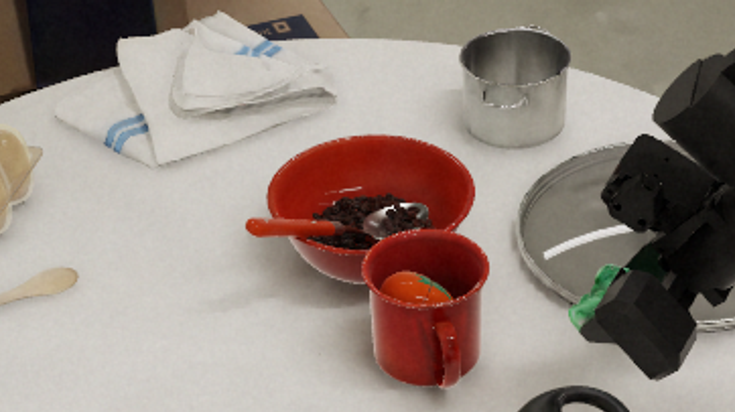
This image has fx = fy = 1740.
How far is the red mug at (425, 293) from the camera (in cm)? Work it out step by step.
Physical size ≈ 11.4 cm
Edge pixels: (425, 229), (425, 385)
Apparent size = 385 - 229 = 156 px
Distance from the camera = focal length * physical size / apparent size = 1740 * 11.4 / 156 = 127.2 cm
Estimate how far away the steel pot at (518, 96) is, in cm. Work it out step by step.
Physical size ≈ 8.7 cm
Edge pixels: (463, 88), (565, 88)
Apparent size = 565 - 463 = 102 px
Distance from the camera = focal length * physical size / apparent size = 1740 * 8.7 / 102 = 148.4 cm
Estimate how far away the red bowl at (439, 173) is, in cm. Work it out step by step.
Physical size ≈ 15.8 cm
Edge pixels: (276, 172), (474, 186)
Apparent size = sqrt((474 - 276)^2 + (186 - 172)^2) = 198 px
Distance from the camera = focal length * physical size / apparent size = 1740 * 15.8 / 198 = 138.8 cm
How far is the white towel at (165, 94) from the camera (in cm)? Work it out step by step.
Physical size ≈ 22.1 cm
Edge pixels: (71, 126), (291, 52)
Apparent size = sqrt((291 - 71)^2 + (126 - 52)^2) = 232 px
Distance from the camera = focal length * physical size / apparent size = 1740 * 22.1 / 232 = 165.8 cm
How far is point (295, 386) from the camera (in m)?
1.27
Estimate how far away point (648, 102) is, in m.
1.54
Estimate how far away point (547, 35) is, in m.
1.51
